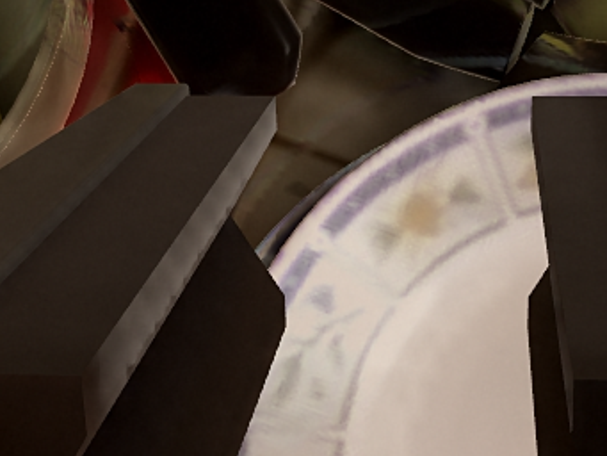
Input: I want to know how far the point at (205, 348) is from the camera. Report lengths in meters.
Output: The camera is 0.095 m from the point at (205, 348).
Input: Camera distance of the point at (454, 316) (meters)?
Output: About 0.320 m from the camera.
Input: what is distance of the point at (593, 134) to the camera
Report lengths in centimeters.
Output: The point at (593, 134) sits about 9.4 cm away.
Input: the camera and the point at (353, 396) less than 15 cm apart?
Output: No
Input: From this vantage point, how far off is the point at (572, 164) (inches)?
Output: Around 3.4 in.
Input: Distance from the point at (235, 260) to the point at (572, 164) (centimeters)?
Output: Around 3.4 cm, point to point.
